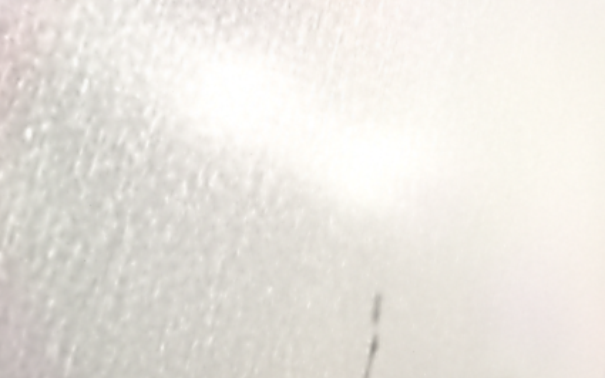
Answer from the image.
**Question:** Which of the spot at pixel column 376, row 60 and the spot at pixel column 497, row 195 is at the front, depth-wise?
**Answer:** The spot at pixel column 376, row 60

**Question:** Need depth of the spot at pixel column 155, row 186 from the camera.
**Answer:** 0.415 meters

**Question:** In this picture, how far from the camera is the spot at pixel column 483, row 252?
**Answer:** 0.658 meters

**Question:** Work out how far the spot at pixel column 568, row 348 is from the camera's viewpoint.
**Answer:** 0.792 meters

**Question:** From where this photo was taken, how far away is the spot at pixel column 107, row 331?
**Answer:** 0.400 meters

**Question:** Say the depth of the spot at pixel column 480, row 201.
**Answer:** 0.649 meters

